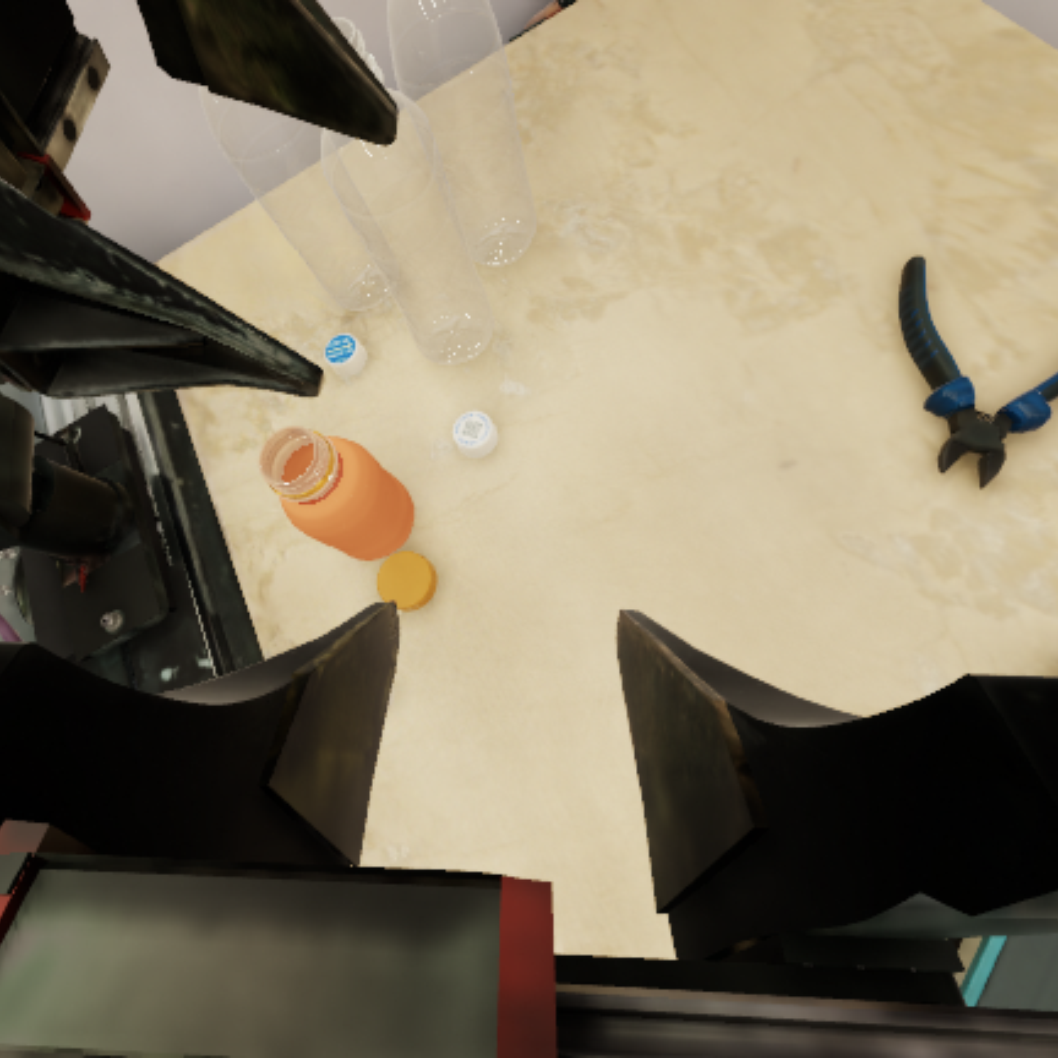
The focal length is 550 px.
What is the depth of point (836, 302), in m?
0.368
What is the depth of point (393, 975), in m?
0.028
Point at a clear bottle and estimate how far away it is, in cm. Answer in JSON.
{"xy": [412, 238], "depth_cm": 30.1}
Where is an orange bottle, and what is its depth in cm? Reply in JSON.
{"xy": [378, 513], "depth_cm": 33.5}
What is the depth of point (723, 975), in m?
0.067
